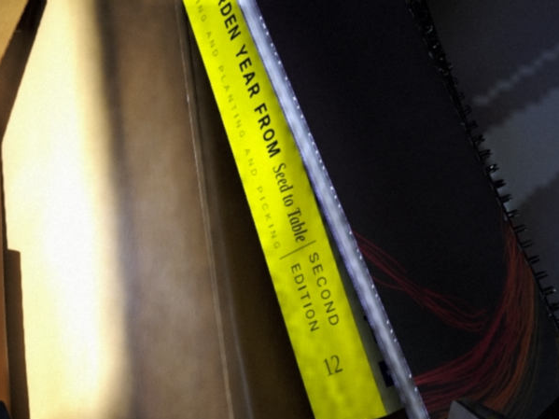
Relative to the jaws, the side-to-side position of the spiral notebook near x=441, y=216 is 8cm to the right.
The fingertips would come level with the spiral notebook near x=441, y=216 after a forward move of 16cm.
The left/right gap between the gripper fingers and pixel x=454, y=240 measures 9cm to the right.
